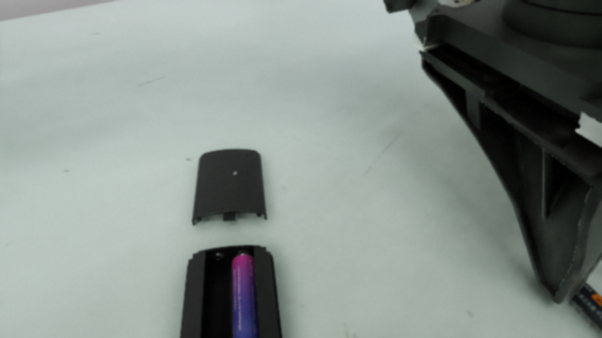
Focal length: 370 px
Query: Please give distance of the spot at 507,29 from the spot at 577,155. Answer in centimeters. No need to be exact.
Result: approx. 5 centimeters
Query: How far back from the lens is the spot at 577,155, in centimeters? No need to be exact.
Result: approx. 11 centimeters
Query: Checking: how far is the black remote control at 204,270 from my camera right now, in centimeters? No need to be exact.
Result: approx. 16 centimeters
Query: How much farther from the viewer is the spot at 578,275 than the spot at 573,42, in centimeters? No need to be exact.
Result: approx. 3 centimeters
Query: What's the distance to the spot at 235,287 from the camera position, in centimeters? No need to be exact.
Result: approx. 15 centimeters
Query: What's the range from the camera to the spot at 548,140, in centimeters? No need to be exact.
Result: approx. 12 centimeters
